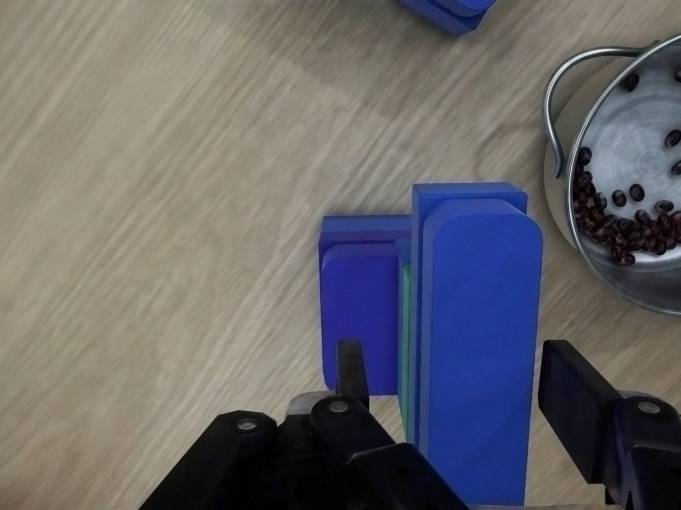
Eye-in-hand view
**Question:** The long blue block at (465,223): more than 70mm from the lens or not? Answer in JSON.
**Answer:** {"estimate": true}

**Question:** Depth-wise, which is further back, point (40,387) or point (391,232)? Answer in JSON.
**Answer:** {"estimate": "point (40,387)"}

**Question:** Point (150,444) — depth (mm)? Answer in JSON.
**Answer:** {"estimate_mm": 341}

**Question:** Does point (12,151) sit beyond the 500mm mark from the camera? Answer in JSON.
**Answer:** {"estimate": false}

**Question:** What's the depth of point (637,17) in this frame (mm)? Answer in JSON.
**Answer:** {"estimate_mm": 278}

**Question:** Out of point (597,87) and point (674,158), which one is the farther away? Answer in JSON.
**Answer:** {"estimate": "point (674,158)"}

